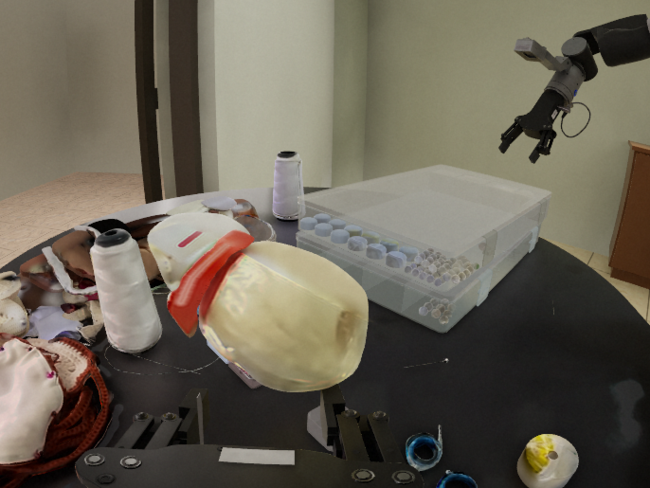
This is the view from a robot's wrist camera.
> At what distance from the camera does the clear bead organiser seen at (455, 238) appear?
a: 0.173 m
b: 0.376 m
b
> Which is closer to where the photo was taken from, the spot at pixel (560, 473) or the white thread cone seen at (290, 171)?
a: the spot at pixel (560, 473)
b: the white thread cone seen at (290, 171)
a
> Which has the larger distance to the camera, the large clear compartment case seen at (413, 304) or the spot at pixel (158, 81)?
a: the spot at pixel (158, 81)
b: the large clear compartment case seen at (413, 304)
a
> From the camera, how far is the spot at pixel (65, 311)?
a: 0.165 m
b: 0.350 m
b
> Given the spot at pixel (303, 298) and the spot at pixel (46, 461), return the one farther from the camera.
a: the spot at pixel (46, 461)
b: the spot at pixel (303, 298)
a
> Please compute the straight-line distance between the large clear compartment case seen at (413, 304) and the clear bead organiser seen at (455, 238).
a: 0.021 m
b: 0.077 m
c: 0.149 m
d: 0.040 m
b
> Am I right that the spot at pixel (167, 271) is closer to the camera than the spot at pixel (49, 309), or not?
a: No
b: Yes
b
